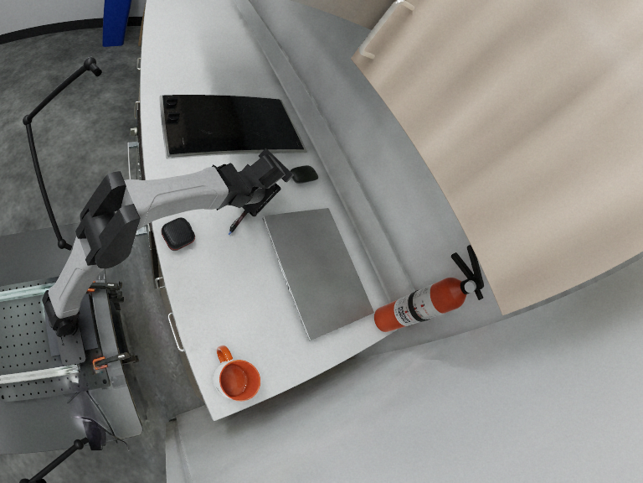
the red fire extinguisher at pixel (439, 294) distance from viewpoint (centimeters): 63.3
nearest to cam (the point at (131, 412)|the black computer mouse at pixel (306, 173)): point at (131, 412)
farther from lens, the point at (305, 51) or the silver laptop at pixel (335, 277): point at (305, 51)
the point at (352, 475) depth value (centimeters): 26.2
